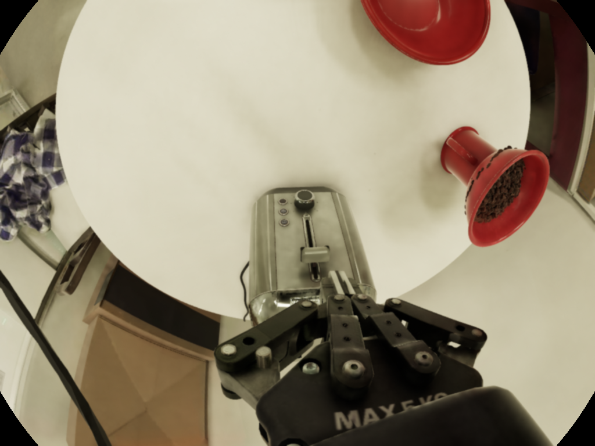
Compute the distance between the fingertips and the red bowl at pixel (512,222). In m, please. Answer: 0.329
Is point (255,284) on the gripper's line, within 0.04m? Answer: No
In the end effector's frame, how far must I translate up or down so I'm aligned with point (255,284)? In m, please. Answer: down: 0.037
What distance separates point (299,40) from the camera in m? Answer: 0.208
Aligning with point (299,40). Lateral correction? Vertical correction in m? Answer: left: 0.023, up: 0.232
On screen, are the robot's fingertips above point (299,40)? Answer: No
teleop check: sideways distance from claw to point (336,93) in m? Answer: right: 0.023
